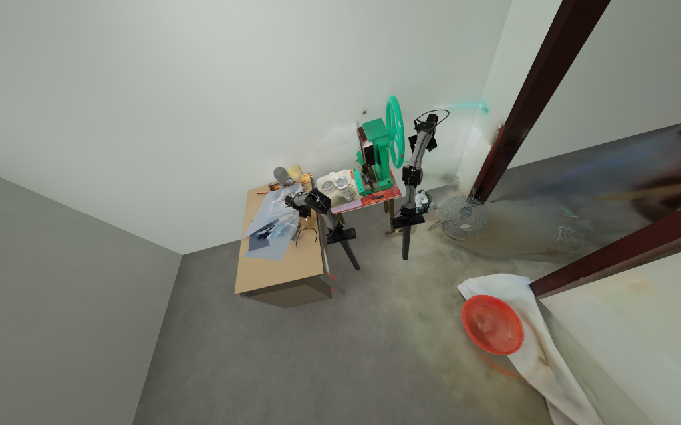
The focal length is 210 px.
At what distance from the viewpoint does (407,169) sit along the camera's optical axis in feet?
3.452

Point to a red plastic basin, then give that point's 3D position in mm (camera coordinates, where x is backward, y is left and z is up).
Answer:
(477, 319), at (-1570, -1026, -797)

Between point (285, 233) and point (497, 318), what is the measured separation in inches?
65.89

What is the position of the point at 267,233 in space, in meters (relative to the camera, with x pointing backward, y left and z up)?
(-1.588, 0.550, -0.158)

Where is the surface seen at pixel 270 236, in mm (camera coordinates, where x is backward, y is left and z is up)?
(-1569, 524, -176)

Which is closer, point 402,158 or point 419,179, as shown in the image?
point 419,179

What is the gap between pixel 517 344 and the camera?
1.397 m

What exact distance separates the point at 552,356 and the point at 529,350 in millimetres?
111

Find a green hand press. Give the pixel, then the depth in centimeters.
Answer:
(383, 136), 125.5 centimeters

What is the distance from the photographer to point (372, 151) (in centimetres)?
128.7

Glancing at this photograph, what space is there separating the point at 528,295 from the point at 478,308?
354 millimetres

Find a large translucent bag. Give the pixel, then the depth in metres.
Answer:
[272, 213], 1.597 metres

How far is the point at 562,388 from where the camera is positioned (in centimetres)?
130.7

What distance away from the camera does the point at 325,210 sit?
1.181m

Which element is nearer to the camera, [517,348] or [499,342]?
[517,348]

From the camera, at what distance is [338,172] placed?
5.861 feet

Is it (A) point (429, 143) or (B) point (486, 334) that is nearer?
(A) point (429, 143)

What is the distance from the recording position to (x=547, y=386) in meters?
1.340

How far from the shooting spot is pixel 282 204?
1.606 metres

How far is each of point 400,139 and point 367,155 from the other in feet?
0.720
